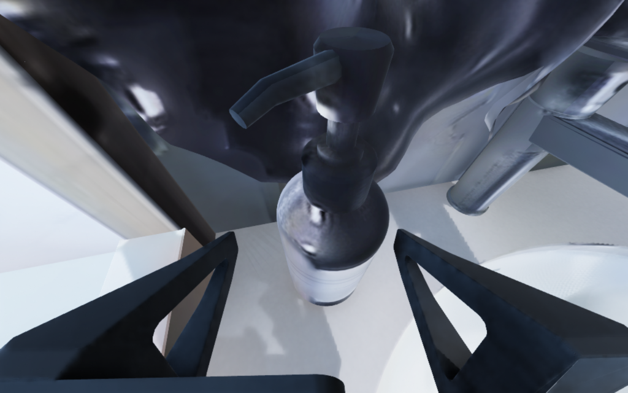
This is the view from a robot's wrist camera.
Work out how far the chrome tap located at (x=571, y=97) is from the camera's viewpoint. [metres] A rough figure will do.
0.13 m.
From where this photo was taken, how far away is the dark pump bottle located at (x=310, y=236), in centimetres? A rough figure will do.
9 cm.
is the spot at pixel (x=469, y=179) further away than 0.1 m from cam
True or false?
True.
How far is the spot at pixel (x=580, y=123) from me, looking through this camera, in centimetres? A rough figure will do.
14 cm.
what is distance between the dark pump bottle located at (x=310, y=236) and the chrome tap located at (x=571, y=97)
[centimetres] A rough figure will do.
19 cm.
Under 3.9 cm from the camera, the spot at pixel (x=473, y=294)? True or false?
False.
